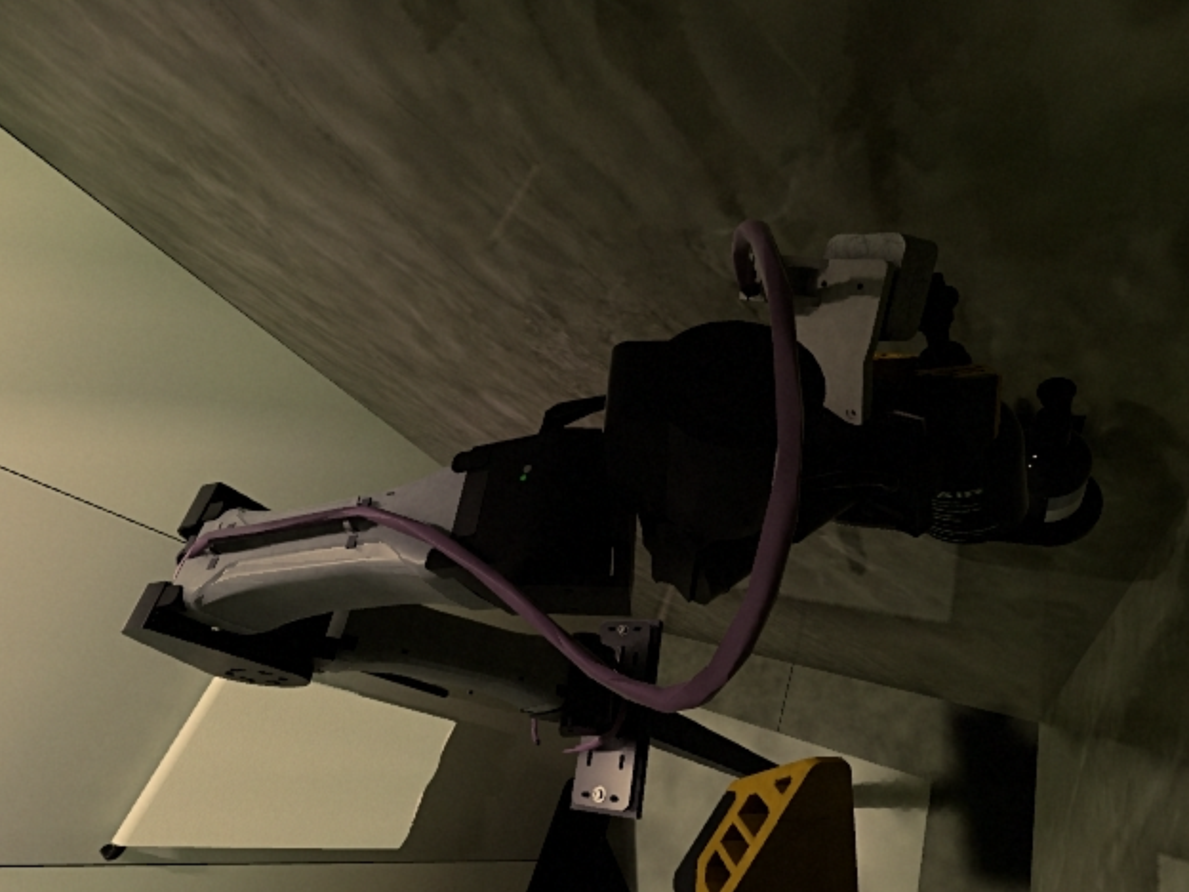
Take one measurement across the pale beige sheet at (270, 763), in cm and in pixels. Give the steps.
Physical span ≈ 50.3 cm
Endpoints: (162, 761), (437, 767)
Span in the image = √((437 − 162)² + (767 − 761)²) = 275 px
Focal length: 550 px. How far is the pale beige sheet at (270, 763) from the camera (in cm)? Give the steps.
Distance from the camera = focal length × physical span ÷ span in the image = 550 × 50.3 ÷ 275 = 100.6 cm
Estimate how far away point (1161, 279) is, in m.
0.371
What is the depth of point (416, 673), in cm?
43.2
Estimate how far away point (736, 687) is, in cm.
183.0
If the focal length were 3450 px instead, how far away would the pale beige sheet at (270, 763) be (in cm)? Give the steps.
Distance from the camera = focal length × physical span ÷ span in the image = 3450 × 50.3 ÷ 275 = 631.0 cm
